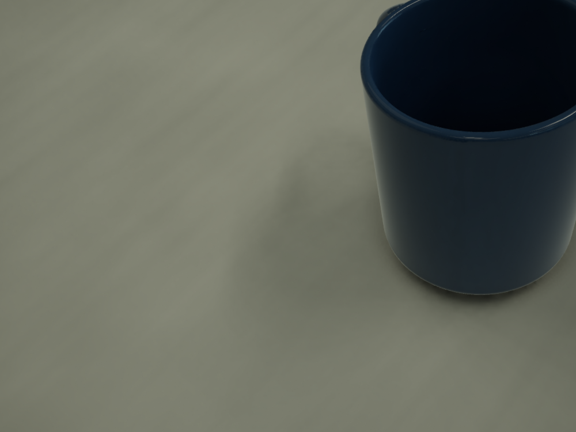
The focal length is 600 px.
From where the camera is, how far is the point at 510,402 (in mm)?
214

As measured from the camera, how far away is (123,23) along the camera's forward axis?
425 mm

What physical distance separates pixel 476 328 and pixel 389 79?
103 mm

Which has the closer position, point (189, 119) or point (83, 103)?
point (189, 119)

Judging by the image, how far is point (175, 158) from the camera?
0.330 meters

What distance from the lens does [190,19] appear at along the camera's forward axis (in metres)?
0.411

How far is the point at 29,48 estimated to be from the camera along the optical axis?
430 millimetres

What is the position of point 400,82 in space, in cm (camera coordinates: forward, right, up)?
(23.3, 4.4, 5.3)

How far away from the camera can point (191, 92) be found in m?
0.362

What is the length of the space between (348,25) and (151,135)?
14.0 cm

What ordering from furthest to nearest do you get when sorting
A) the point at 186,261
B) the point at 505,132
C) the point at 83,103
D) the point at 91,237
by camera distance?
the point at 83,103
the point at 91,237
the point at 186,261
the point at 505,132

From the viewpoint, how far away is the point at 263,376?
0.241 metres

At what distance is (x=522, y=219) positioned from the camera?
7.71 inches

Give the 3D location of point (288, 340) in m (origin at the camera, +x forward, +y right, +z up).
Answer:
(0.248, 0.000, -0.052)

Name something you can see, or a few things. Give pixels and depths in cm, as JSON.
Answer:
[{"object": "mug", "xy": [499, 207], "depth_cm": 19.0}]

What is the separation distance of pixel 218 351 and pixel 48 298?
0.307 feet

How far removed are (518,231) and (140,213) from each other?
0.620 ft

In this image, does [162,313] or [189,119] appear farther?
[189,119]
